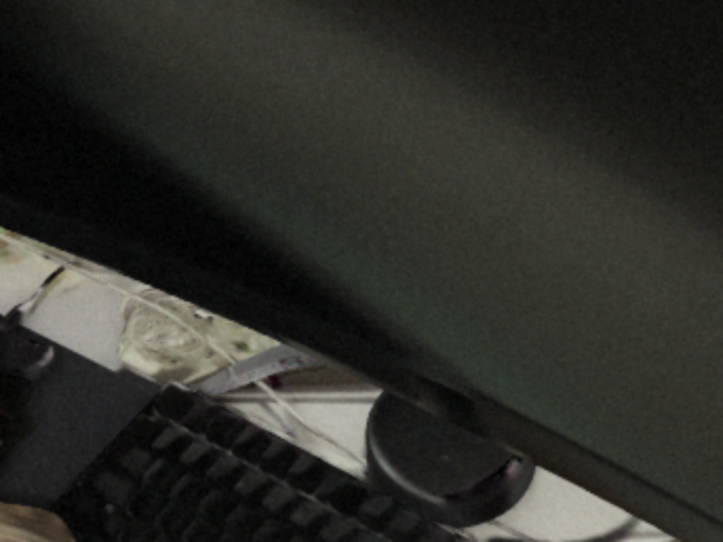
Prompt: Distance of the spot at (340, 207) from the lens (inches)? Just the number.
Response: 32.7

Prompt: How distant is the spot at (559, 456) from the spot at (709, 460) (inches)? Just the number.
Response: 3.4

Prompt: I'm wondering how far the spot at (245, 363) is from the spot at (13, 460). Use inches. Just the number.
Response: 5.7

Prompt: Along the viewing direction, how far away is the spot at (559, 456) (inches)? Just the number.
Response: 32.5

